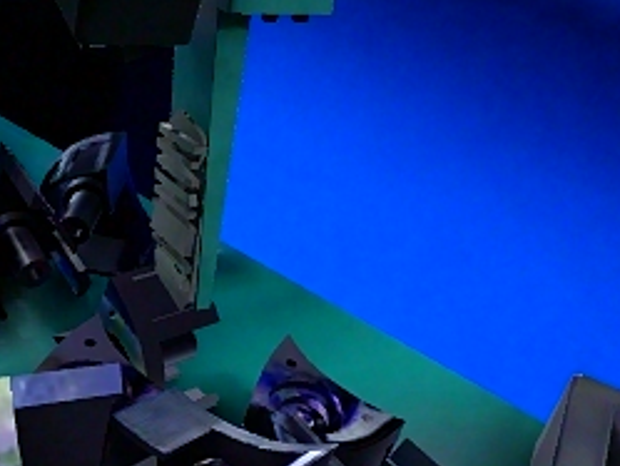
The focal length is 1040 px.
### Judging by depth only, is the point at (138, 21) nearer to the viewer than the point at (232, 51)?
Yes.

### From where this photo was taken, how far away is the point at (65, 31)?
Roughly 68.2 cm from the viewpoint.

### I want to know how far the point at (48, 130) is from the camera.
Roughly 72.1 cm from the viewpoint.

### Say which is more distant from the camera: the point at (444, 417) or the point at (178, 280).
The point at (444, 417), I'd say.

